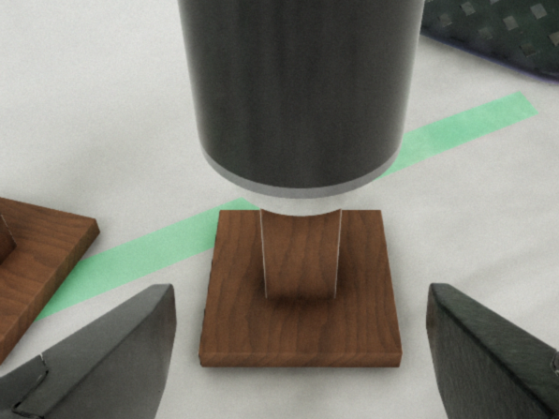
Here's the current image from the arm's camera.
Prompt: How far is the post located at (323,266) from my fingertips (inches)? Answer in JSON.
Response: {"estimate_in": 1.7}

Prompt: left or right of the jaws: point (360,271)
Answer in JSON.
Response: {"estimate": "right"}

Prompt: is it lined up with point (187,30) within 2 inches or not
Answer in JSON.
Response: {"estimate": false}

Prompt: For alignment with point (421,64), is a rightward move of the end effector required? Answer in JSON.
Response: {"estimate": true}

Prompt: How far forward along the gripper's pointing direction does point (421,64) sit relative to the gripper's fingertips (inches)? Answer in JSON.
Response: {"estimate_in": 7.8}

